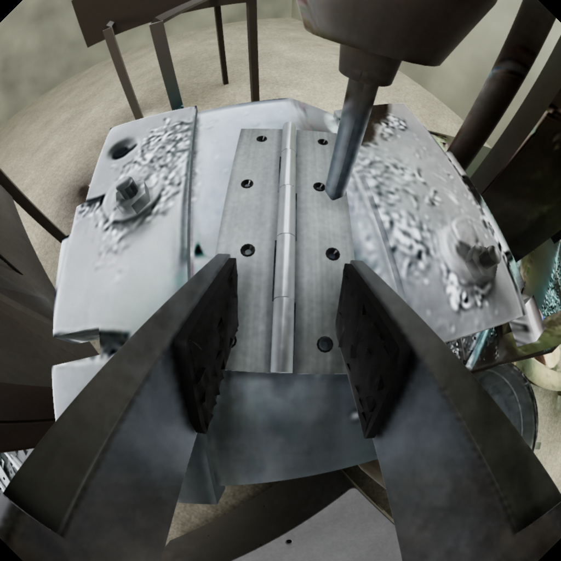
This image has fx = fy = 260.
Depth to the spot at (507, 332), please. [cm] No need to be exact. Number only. 28
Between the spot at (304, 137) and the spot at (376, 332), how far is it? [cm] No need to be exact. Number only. 12
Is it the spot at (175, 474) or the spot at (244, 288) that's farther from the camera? spot at (244, 288)
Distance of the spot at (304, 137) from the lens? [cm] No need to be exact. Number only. 13
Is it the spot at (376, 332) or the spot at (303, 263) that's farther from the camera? spot at (303, 263)
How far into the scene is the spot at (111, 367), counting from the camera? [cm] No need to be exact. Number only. 3
